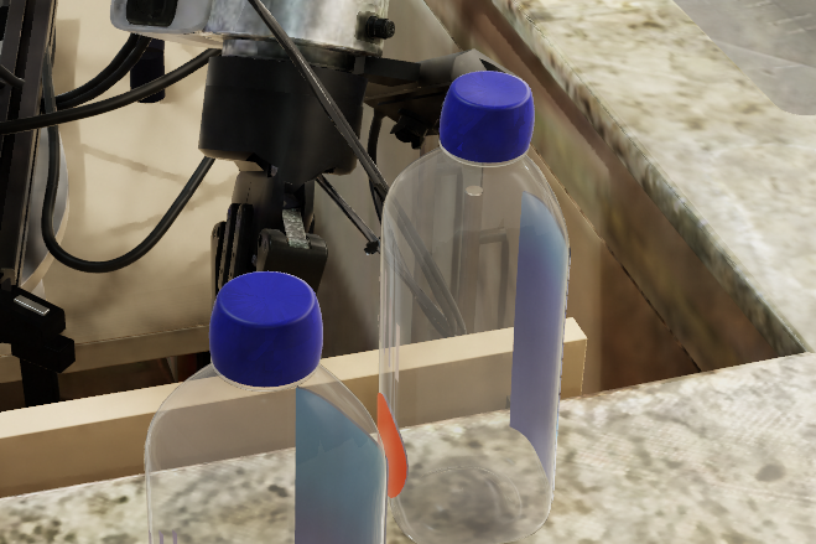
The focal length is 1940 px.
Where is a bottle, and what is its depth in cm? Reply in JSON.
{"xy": [463, 243], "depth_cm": 64.7}
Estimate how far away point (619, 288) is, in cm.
109.3
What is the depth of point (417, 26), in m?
1.385
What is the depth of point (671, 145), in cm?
98.9
